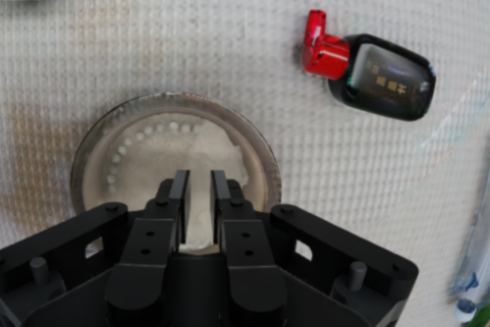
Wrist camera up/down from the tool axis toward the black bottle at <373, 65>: Up
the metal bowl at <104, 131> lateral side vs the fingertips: Left
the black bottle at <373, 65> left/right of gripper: Right
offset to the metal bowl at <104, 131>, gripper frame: Left by 2.2 inches, up by 1.0 inches, forward by 1.2 inches
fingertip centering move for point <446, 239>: Right by 10.1 inches, down by 4.0 inches
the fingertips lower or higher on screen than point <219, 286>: Higher
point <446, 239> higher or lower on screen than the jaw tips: Lower
